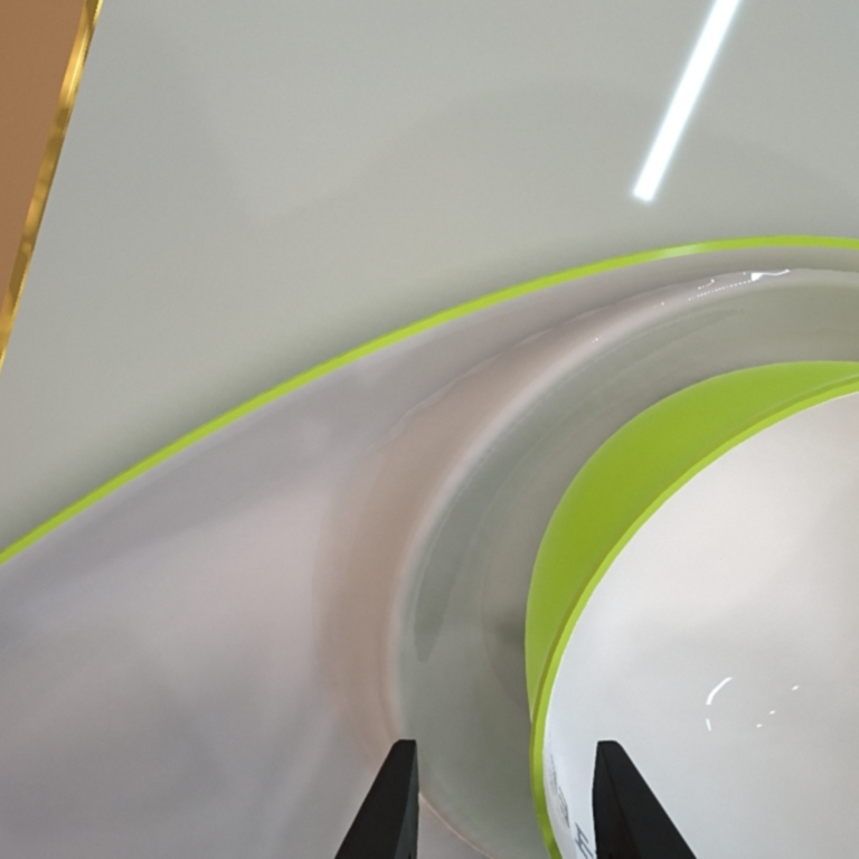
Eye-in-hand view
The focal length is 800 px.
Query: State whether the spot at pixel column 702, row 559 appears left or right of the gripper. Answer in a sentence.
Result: Relative to the end effector, the spot at pixel column 702, row 559 falls on the right.
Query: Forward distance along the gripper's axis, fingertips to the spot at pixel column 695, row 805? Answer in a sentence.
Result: The spot at pixel column 695, row 805 lies ahead of the gripper tips, along the gripper axis, by 27 millimeters.
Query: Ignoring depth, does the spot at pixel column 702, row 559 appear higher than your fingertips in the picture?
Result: Yes.
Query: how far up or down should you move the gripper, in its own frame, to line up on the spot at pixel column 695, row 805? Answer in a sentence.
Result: Seen from the wrist camera, the spot at pixel column 695, row 805 sits off the gripper axis vertically, at 46 millimeters down.
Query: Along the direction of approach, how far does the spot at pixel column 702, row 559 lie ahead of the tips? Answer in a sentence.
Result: The gripper's remaining advance to be level with the spot at pixel column 702, row 559 is 60 millimeters.
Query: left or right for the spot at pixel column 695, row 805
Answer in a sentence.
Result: The lateral correction needed for the spot at pixel column 695, row 805 is to the right.
